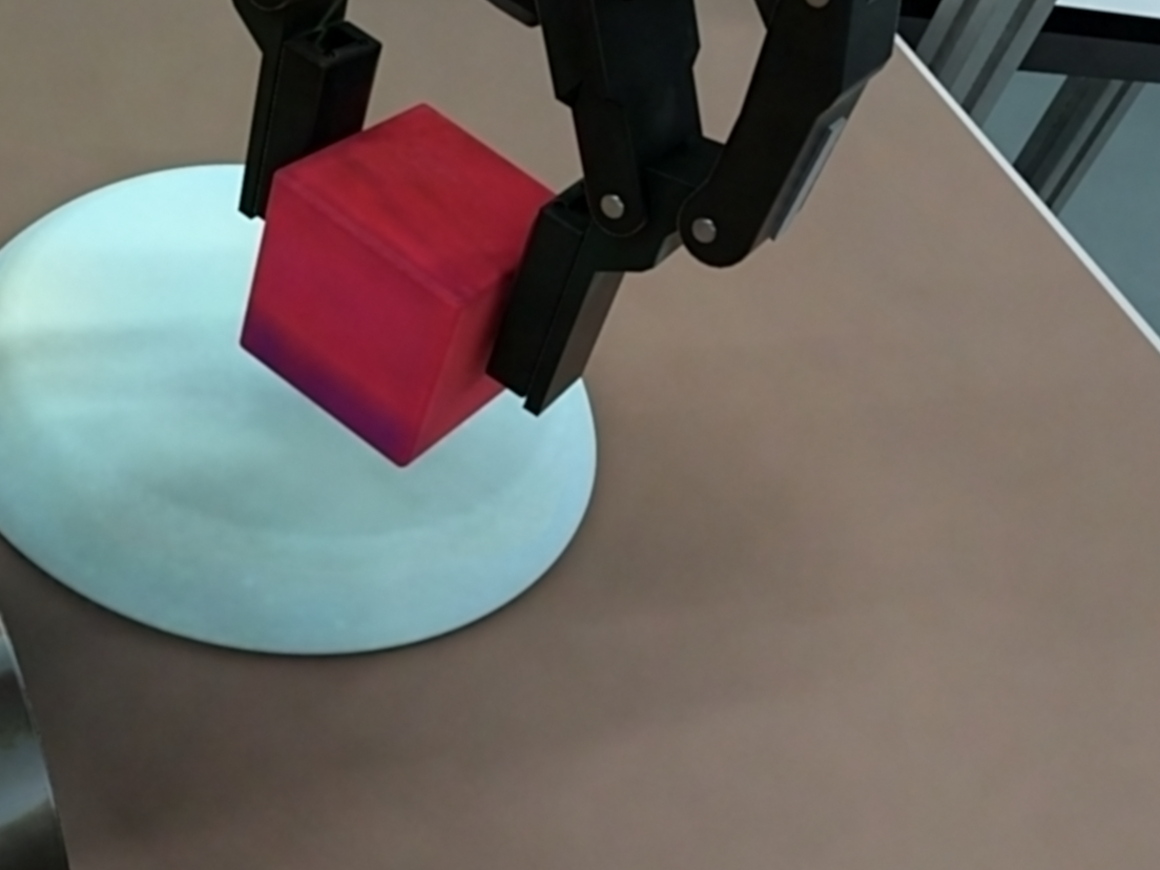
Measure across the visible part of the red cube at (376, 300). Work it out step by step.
Physical span ≈ 6.8 cm
Edge pixels: (308, 399), (485, 145)
Apparent span = √((485 − 308)² + (399 − 145)²) = 310 px
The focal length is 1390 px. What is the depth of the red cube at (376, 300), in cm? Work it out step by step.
Distance = focal length × physical span ÷ apparent span = 1390 × 6.8 ÷ 310 = 30.5 cm
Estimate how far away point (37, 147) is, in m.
0.44
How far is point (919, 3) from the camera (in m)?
0.83
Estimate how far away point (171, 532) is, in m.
0.33
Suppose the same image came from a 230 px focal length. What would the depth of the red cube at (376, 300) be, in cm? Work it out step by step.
Distance = focal length × physical span ÷ apparent span = 230 × 6.8 ÷ 310 = 5.0 cm
